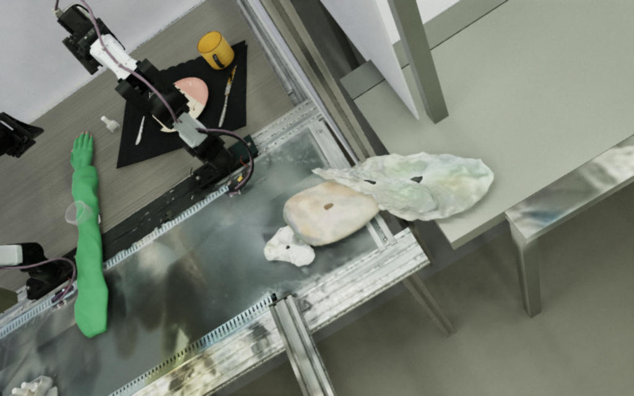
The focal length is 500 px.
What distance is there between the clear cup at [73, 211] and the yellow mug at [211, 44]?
Somewhere around 2.2 ft.
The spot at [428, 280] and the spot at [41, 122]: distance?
My estimate is 5.1 ft.
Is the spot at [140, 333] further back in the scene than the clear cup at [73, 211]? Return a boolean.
false
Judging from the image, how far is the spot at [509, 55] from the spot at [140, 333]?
They're about 3.8 ft apart.
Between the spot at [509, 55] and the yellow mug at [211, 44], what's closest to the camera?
The spot at [509, 55] is the nearer one.
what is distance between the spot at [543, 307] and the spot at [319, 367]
Around 3.2 ft, point to point.
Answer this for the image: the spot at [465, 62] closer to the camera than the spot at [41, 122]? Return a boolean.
true
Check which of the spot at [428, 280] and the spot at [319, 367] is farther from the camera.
the spot at [428, 280]
